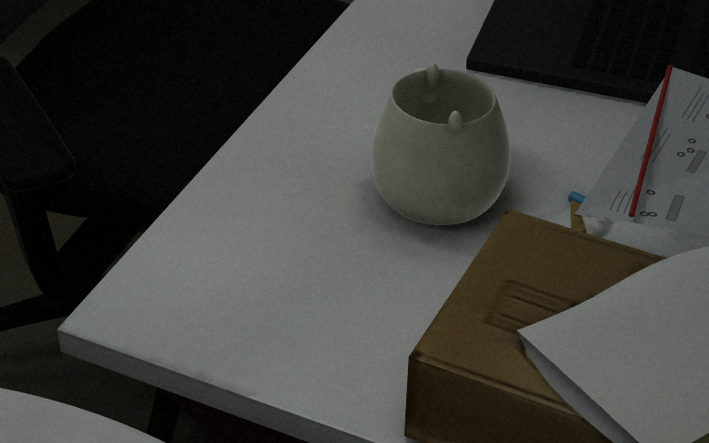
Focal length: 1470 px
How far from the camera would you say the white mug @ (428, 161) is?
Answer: 120cm
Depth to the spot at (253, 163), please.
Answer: 131cm
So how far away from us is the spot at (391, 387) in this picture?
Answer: 110cm
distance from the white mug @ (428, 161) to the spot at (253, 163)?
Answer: 19cm
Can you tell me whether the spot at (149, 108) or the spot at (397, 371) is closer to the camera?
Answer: the spot at (397, 371)
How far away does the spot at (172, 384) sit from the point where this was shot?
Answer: 112cm
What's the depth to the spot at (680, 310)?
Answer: 103cm
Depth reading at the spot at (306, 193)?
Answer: 128cm
